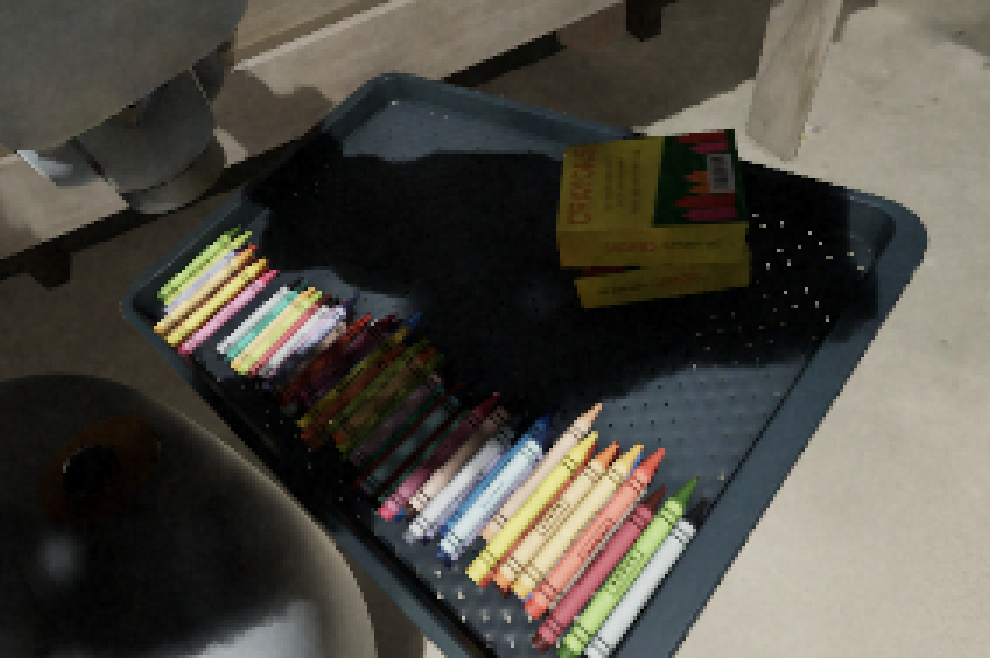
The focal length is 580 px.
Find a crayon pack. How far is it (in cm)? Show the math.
Position in the image: (662, 176)
Edge pixels: (560, 203), (744, 195)
Size in pixels = √((744 - 560)² + (203 - 195)²) = 184 px
Physical size ≈ 8.9 cm
Distance = focal length · physical size / size in pixels = 580 · 8.9 / 184 = 28.1 cm
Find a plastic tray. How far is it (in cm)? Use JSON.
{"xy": [890, 243], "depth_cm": 28.9}
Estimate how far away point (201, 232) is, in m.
0.47
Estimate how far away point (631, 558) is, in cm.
25.3
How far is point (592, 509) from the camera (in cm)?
26.2
